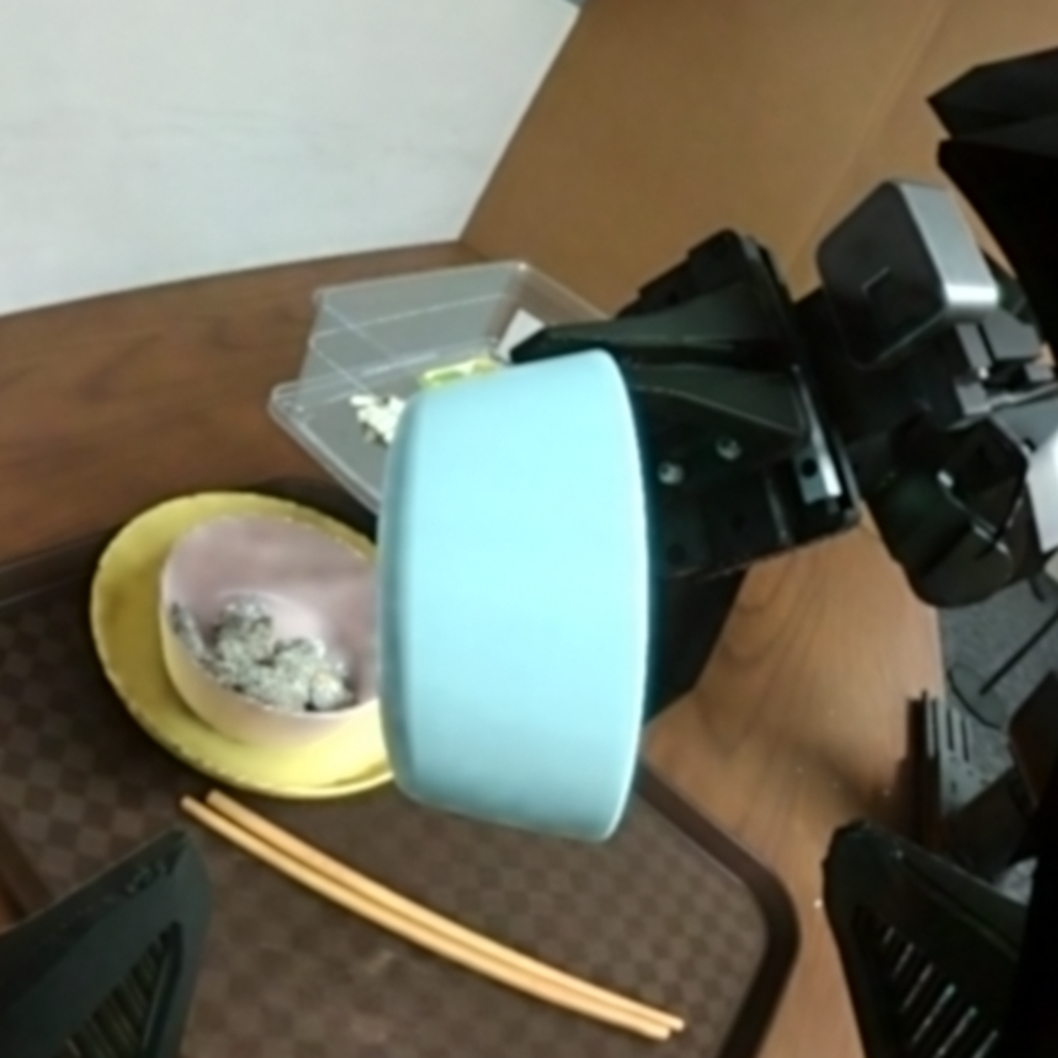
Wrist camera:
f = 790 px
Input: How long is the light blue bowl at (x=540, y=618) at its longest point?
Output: 9.7 centimeters
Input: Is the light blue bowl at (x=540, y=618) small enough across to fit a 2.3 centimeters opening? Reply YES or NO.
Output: NO
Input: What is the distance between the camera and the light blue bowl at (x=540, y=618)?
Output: 13.4 centimeters
